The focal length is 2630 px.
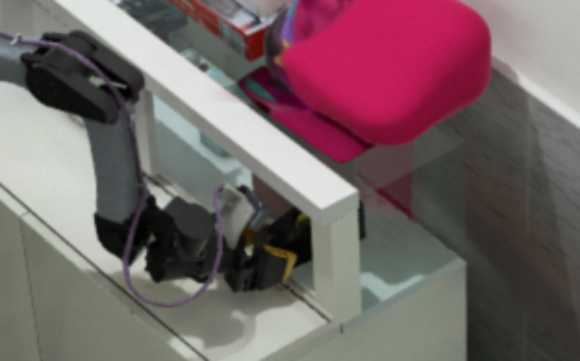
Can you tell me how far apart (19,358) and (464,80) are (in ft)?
3.04

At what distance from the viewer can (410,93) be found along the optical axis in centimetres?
350.4

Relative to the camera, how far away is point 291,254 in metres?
3.61

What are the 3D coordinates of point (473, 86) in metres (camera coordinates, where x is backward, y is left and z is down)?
(-3.553, -0.248, -0.128)

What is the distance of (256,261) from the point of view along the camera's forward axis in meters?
3.57

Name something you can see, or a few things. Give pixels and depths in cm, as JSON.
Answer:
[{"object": "pink backpack", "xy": [353, 41], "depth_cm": 357.7}, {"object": "white printed carton", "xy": [269, 0], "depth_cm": 369.5}]

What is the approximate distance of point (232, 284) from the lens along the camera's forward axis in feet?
11.75

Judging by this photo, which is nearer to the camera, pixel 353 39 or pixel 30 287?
pixel 353 39

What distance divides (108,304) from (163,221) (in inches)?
9.37

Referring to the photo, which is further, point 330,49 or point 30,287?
point 30,287

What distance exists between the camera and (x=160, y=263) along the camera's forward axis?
3525 mm

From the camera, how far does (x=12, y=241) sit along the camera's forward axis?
152.32 inches

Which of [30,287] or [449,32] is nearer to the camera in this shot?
[449,32]

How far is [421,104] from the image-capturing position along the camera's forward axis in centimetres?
350.6

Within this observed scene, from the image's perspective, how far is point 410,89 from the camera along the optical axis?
350.5 centimetres

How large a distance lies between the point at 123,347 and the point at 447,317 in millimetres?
462

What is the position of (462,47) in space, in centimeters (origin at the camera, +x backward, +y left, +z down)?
(-351.4, -23.1, -17.9)

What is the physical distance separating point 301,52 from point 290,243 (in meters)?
0.26
